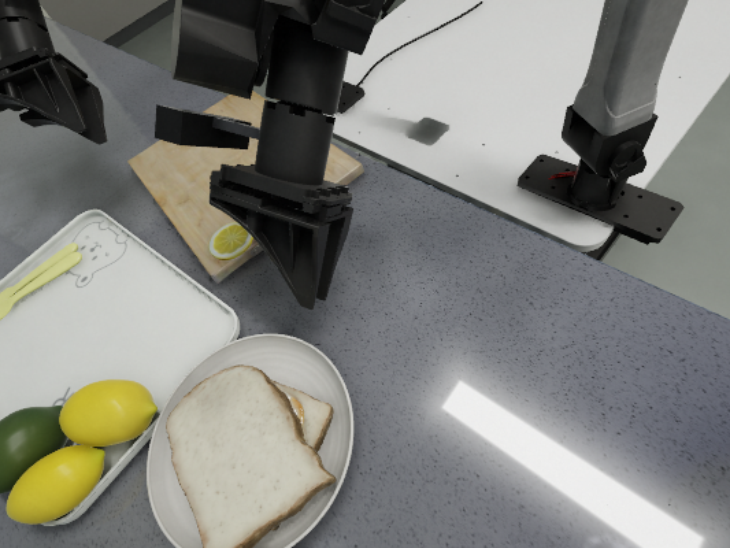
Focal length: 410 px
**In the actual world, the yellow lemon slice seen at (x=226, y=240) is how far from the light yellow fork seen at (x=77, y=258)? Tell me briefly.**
Straight line: 23.7 cm.

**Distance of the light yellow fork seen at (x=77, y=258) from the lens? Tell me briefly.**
It's 56.5 cm away.

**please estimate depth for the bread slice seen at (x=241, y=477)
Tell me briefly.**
Roughly 32.9 cm.

